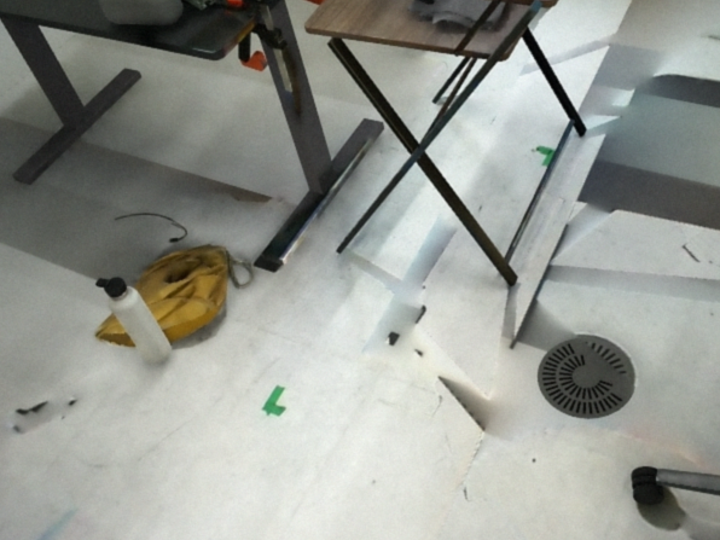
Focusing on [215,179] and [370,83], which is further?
[215,179]

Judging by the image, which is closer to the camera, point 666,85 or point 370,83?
point 370,83

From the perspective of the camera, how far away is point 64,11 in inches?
77.53

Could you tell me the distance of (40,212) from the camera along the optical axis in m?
2.625

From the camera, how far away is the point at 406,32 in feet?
5.443

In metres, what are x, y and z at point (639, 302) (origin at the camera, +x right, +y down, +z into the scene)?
(0.672, 0.078, 1.984)

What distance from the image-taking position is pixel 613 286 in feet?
6.658

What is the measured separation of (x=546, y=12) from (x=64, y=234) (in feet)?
5.678

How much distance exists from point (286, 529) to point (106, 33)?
1.151 m

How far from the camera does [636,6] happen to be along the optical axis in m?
2.765

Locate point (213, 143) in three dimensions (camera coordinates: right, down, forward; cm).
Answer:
(-46.8, -40.5, 269.5)

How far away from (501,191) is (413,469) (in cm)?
86.8

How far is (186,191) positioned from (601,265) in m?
1.250

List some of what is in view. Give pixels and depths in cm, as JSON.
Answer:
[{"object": "white bottle", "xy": [140, 314], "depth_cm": 201.1}, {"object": "yellow bag", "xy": [197, 282], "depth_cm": 220.4}]

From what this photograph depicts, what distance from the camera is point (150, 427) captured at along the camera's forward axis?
2017 mm

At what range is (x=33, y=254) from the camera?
2502mm

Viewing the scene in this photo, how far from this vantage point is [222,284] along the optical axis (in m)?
2.172
